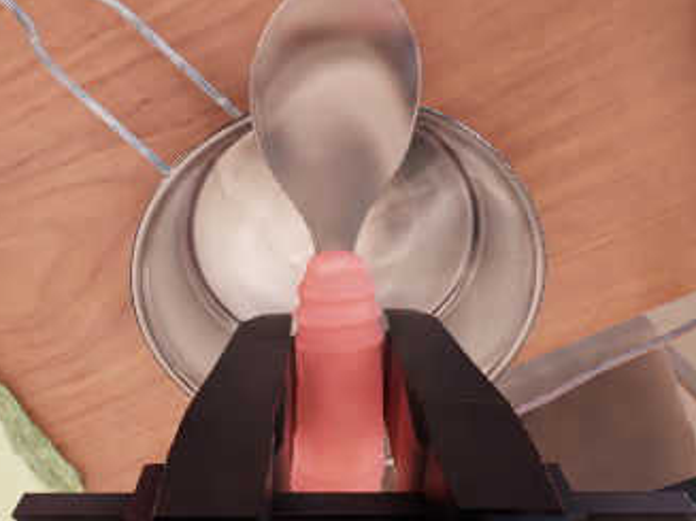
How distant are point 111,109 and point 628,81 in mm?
142

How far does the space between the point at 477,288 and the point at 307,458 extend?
0.219ft

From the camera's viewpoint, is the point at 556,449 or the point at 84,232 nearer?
the point at 84,232

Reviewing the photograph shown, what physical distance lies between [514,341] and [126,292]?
11.5cm

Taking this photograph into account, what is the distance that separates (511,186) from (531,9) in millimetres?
49

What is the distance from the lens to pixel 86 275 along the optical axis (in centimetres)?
13.9

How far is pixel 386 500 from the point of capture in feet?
0.249

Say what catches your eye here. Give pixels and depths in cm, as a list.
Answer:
- silver pot (252, 247): 13.6 cm
- spoon (352, 60): 7.6 cm

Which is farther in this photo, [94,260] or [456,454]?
[94,260]

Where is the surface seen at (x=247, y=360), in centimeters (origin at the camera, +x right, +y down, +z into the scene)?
(-1.9, 1.7, 8.9)

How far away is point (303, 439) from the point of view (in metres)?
0.106

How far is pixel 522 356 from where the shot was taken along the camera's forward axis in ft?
0.560

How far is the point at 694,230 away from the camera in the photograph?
14.9cm

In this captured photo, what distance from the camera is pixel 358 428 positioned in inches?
4.11

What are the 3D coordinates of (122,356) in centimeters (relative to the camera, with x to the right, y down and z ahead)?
(-7.8, 3.0, 15.7)

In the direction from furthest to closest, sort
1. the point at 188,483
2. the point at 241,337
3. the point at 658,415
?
1. the point at 658,415
2. the point at 241,337
3. the point at 188,483

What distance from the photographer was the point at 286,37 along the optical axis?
0.232 feet

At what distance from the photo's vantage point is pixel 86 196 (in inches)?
4.92
